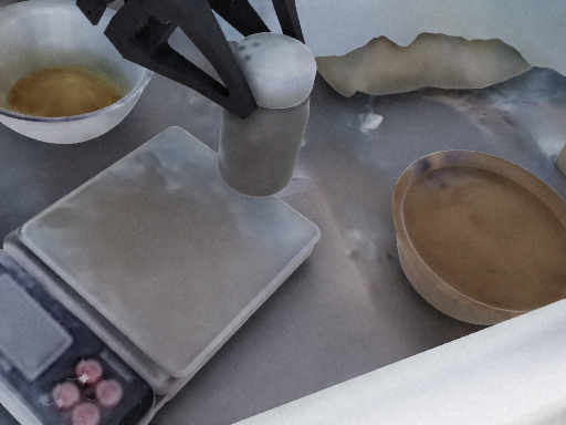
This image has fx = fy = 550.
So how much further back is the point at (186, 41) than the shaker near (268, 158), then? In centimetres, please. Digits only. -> 24.6
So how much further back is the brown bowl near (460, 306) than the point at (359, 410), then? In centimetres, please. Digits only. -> 26.8
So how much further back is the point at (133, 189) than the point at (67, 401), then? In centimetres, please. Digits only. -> 8.3
